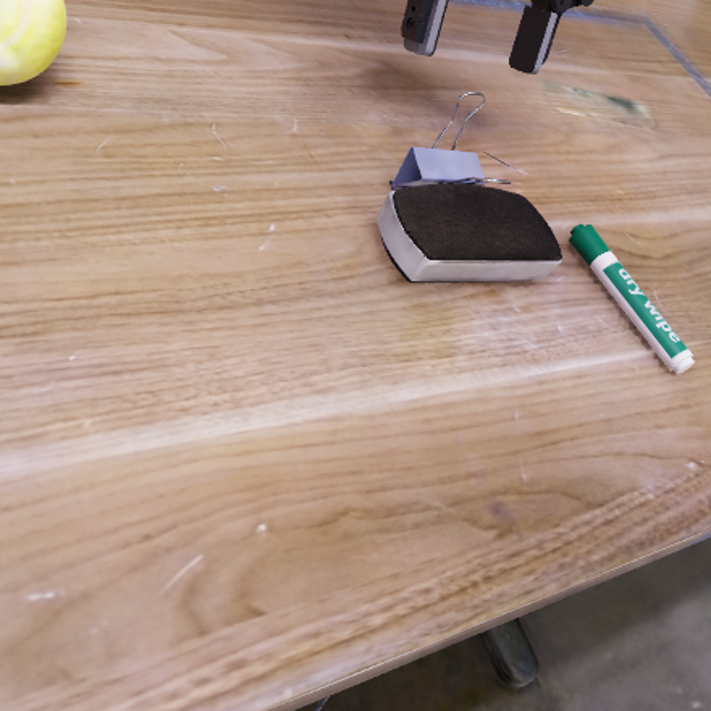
straight-line distance the green marker pen @ (611,272) to the grey paper clamp @ (462,164) (metres) ... 0.121
the grey paper clamp @ (462,164) distance to camera (metres) ... 0.566
farther item, the green marker pen @ (611,272) vs the spot at (336,593) ... green marker pen @ (611,272)
more remote of the spot at (99,340) and the whiteboard eraser @ (500,223) ... whiteboard eraser @ (500,223)
range to the spot at (120,306) (metres) ... 0.418
the spot at (601,590) rearward offset from the spot at (167,501) (metres) ... 1.004
